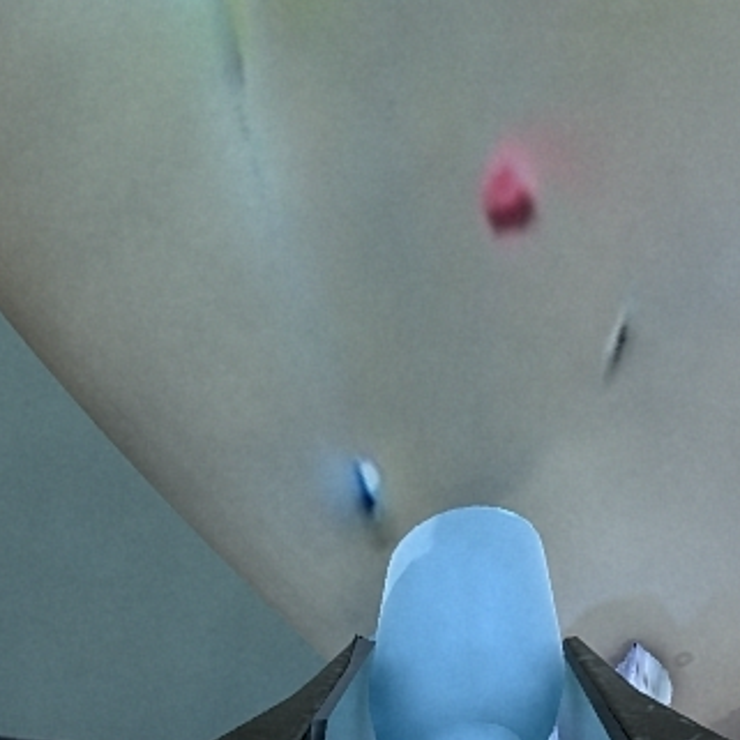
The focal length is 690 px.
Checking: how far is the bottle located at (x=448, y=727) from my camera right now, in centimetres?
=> 10.2 centimetres
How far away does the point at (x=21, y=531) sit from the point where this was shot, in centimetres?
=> 16.8 centimetres
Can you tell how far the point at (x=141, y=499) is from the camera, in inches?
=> 8.3 inches
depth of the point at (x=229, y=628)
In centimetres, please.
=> 20.3 centimetres
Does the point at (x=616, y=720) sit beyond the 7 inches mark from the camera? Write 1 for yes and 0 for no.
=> 0
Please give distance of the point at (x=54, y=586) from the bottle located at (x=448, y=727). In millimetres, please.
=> 116 millimetres
